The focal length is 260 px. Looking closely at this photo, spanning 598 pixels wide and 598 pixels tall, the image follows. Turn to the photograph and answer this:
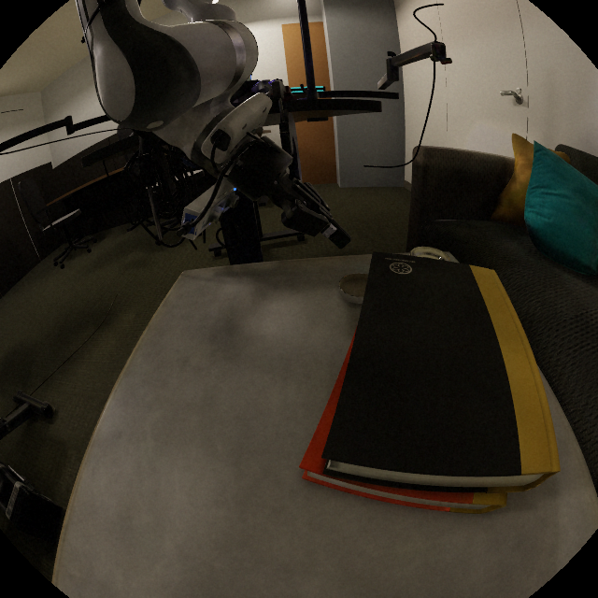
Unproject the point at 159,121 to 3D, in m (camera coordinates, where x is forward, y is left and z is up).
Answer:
(0.159, 0.116, 0.147)

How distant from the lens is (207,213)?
0.287 metres

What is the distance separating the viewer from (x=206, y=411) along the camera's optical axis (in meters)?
0.243

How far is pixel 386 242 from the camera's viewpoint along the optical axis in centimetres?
150.6

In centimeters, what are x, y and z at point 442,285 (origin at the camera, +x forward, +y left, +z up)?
(23.4, -14.4, 1.4)

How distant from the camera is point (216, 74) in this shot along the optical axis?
0.532 ft

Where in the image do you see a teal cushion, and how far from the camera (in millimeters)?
[550,229], 392 millimeters

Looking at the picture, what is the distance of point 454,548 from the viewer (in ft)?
0.353

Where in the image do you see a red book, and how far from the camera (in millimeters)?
(382, 494), 153 millimeters

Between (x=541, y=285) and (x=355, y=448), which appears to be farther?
(x=541, y=285)

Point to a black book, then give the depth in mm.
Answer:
(411, 358), 168 mm

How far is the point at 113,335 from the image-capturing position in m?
1.033

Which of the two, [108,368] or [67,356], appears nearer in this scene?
[108,368]

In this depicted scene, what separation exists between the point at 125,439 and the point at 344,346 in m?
0.277

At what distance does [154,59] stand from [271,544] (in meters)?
0.368

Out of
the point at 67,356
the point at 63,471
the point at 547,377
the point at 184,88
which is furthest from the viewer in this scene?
the point at 67,356

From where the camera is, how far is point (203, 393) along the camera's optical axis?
0.858 ft

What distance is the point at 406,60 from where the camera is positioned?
361 millimetres

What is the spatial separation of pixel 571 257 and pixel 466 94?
1.547 m

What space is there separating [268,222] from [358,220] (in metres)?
0.688
